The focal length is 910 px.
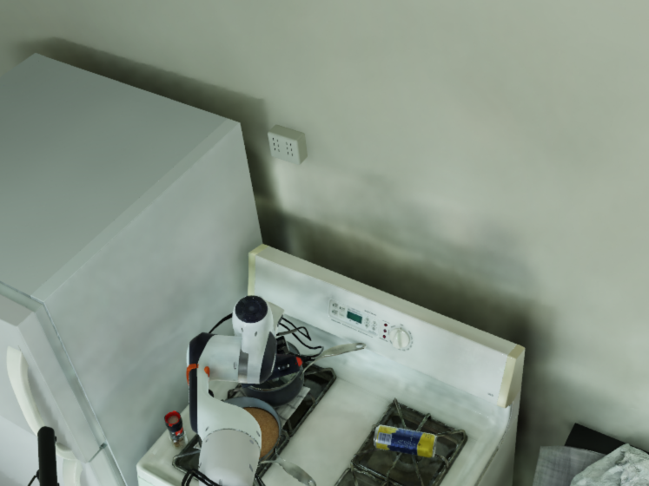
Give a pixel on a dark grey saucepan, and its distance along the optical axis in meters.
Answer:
(278,395), 2.291 meters

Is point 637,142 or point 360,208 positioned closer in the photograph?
point 637,142

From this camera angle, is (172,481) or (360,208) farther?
(360,208)

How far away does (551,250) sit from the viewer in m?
2.11

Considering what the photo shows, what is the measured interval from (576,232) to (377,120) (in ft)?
1.72

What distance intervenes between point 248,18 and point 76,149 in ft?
1.70

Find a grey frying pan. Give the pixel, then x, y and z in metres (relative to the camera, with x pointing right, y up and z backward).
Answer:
[304,477], at (-0.046, -0.540, -2.092)

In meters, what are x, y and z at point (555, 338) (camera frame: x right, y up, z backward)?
(0.588, -0.244, -2.305)

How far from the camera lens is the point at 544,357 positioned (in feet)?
7.79

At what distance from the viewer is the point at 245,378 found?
6.218 ft

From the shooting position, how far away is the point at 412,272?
244.3cm

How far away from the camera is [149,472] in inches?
89.20

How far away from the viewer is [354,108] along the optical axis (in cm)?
216.1

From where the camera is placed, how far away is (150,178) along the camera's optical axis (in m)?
2.11

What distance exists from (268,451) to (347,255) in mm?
619

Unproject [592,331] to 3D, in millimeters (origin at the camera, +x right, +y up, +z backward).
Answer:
(656, -218, -2214)

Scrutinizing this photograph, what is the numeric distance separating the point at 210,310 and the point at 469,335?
69.3cm

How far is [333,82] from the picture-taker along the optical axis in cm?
214.6

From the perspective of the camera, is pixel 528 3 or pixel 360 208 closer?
pixel 528 3
